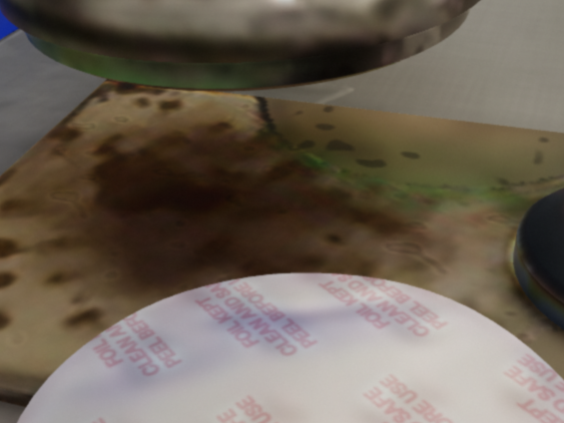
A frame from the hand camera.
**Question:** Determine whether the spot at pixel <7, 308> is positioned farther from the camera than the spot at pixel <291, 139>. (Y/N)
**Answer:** N

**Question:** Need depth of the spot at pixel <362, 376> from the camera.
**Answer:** 9.0 cm

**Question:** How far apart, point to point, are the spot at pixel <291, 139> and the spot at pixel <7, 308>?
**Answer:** 13.0 cm

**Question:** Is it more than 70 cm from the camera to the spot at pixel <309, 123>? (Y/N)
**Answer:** N

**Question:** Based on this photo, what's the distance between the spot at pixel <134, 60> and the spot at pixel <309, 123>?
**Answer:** 15.6 cm

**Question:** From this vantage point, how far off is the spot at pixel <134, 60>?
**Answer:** 17.3 cm

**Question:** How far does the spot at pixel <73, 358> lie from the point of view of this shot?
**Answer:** 9.3 cm

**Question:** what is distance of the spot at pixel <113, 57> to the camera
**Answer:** 17.5 cm

